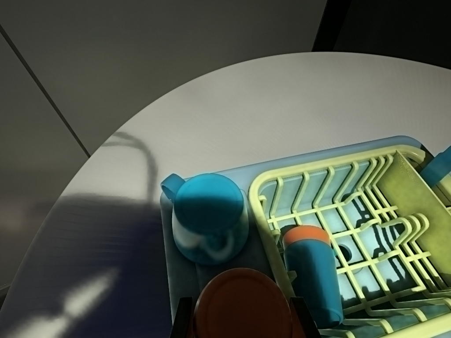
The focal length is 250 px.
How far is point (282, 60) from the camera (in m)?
0.510
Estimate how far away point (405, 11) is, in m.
0.851
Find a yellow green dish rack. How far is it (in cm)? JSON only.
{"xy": [418, 212], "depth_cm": 22.5}
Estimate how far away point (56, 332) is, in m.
0.236
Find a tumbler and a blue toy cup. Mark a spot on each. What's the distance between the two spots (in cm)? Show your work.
Tumbler: at (297, 232), depth ~ 21.3 cm
Blue toy cup: at (217, 224), depth ~ 15.0 cm
Offset across the image ~ 7.0 cm
Depth offset = 21.3 - 15.0 = 6.3 cm
Total distance = sqrt(offset across the image**2 + depth offset**2) = sqrt(7.0**2 + 6.3**2) = 9.4 cm
